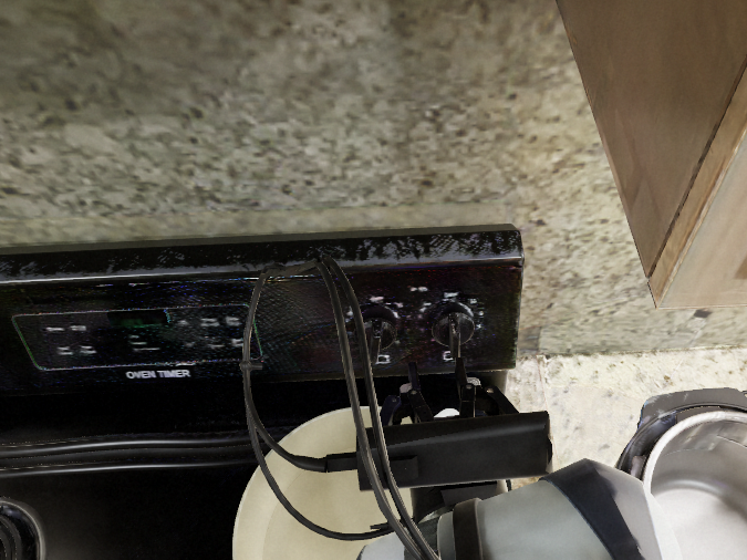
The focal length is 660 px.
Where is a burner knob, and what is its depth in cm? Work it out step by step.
Location: (453, 331)
Endpoints: (441, 344), (470, 318)
Apparent span = √((470 - 441)² + (344 - 318)²) = 39 px
True span ≈ 4.1 cm
Depth = focal length · true span / apparent span = 660 · 4.1 / 39 = 69.4 cm
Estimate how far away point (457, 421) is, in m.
0.447
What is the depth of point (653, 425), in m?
0.699
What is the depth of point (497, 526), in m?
0.333
